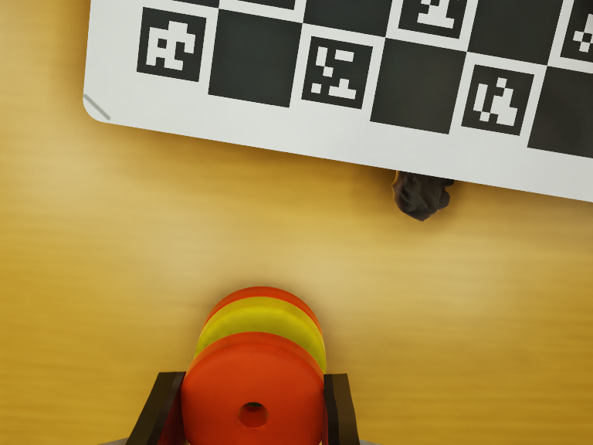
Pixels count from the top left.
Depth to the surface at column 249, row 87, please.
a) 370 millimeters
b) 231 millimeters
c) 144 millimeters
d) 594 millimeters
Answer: c
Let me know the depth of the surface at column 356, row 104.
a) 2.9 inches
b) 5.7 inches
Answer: b
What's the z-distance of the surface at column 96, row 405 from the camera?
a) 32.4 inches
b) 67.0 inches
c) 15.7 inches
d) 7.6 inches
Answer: d
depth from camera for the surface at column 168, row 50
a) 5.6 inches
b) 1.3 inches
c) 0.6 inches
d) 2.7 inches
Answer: a
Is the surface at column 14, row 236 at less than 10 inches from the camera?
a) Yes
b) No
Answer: a
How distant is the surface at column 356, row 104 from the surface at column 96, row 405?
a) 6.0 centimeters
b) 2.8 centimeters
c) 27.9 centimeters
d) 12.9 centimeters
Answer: d
